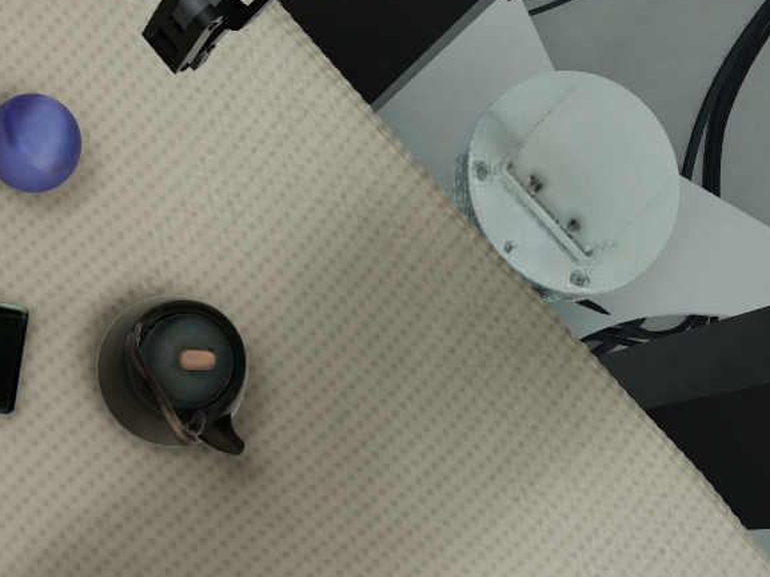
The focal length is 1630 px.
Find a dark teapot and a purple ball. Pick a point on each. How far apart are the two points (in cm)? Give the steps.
Dark teapot: pixel (142, 408), depth ≈ 106.1 cm
Purple ball: pixel (31, 138), depth ≈ 104.8 cm
Offset in the image plane ≈ 18.6 cm
Depth offset = 106.1 - 104.8 = 1.3 cm
Straight-line distance = √(offset in the image plane² + depth offset²) = √(18.6² + 1.3²) = 18.6 cm
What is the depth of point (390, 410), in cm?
114.8
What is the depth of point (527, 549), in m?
1.16
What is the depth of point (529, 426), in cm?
116.6
